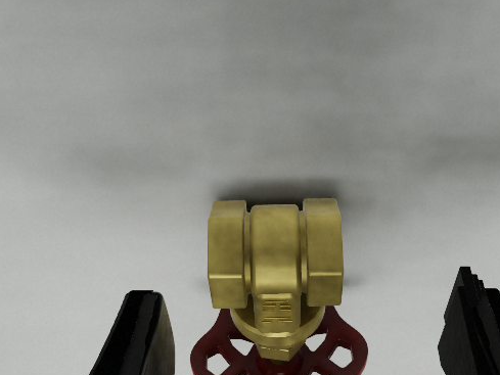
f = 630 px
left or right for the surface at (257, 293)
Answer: left
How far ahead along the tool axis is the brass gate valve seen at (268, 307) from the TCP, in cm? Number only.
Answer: 1.6
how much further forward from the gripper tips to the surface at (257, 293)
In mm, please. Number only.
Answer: 17
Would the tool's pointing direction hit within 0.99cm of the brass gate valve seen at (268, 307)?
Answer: No
